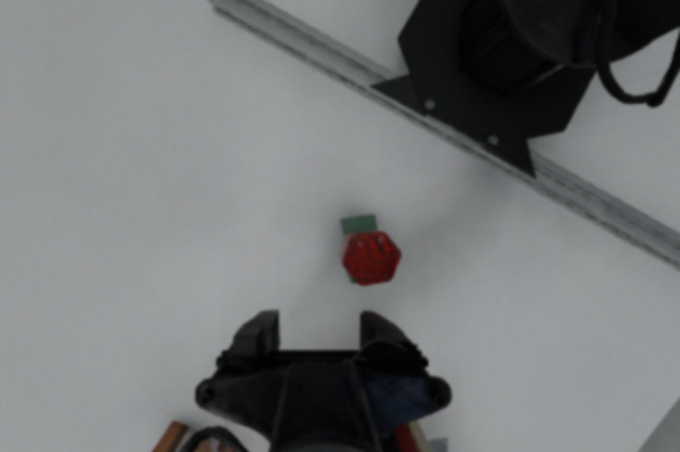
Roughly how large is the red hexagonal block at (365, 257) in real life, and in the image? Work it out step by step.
True span ~ 4.5 cm
Edge pixels: (338, 257), (400, 257)
Apparent span = 400 - 338 = 62 px
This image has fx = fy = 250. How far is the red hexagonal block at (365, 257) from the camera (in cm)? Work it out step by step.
Distance from the camera = focal length * true span / apparent span = 250 * 4.5 / 62 = 18.1 cm
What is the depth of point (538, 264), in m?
0.26
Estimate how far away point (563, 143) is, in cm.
24.5
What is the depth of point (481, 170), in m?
0.25
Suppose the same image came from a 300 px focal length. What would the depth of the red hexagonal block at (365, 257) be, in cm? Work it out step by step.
Distance from the camera = focal length * true span / apparent span = 300 * 4.5 / 62 = 21.8 cm
